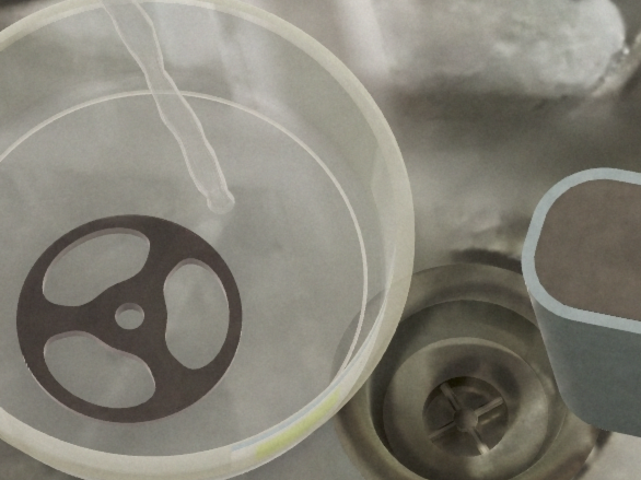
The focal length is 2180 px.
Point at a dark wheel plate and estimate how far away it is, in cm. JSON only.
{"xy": [51, 317], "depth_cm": 95.1}
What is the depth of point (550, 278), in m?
0.602
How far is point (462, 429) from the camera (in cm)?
99.7
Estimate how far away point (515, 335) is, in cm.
99.9
